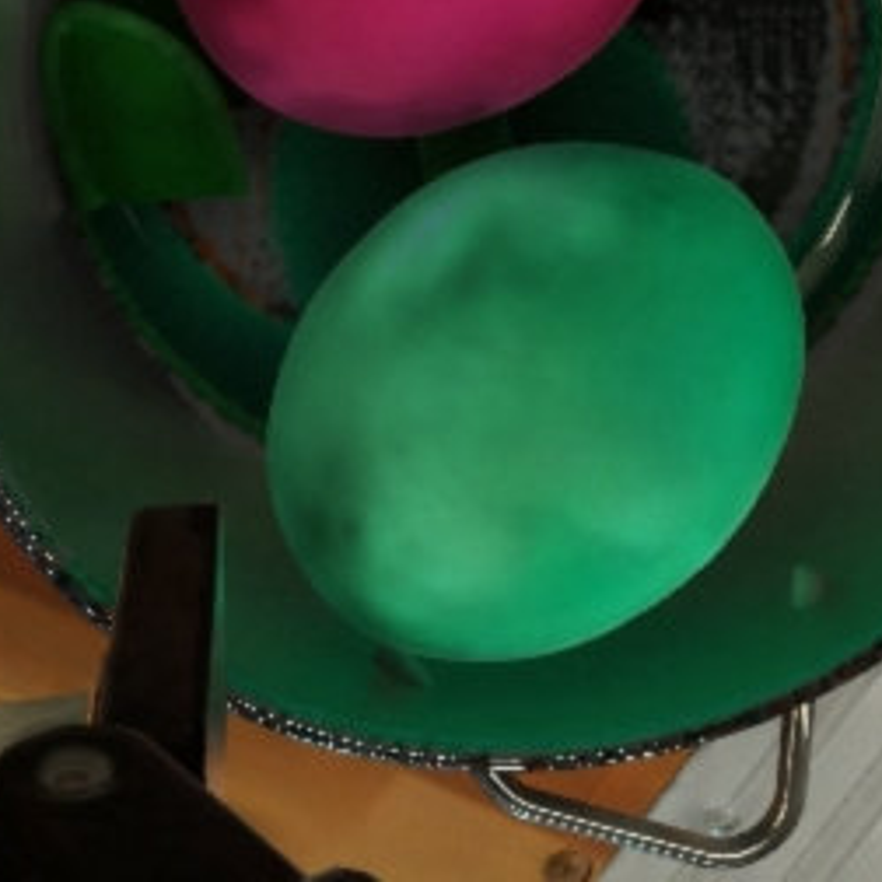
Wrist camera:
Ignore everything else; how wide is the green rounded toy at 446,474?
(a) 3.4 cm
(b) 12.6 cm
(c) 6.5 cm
c
